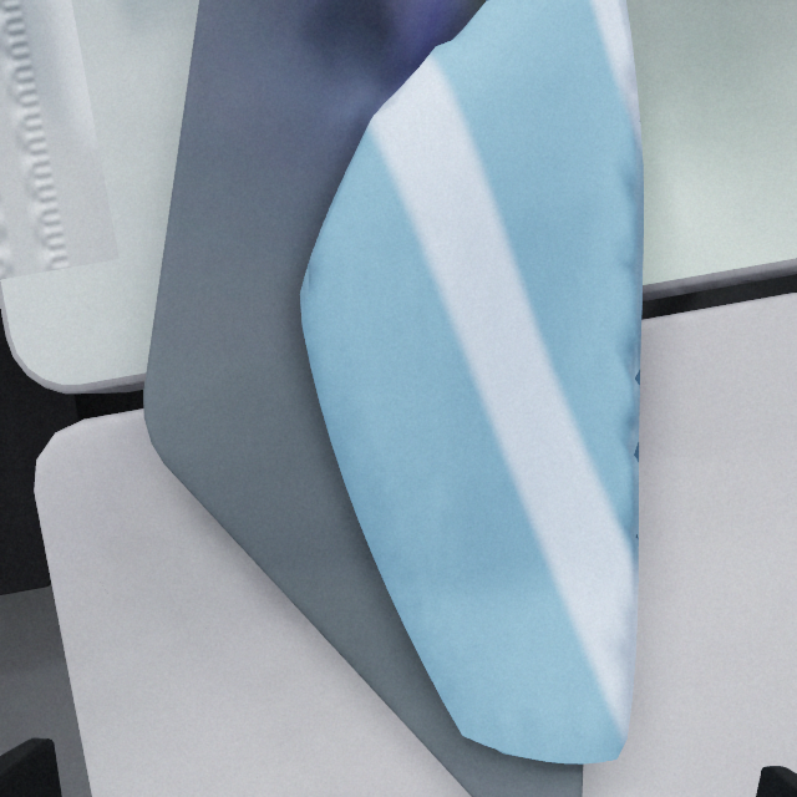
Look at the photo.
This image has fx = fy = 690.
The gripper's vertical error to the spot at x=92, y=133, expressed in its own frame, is 4 inches up.
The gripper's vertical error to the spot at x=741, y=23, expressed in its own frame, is 5 inches up.
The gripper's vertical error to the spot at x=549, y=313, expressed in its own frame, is 2 inches up.
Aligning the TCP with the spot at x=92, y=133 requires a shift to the left.
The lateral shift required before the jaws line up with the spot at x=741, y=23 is 3 inches to the right.
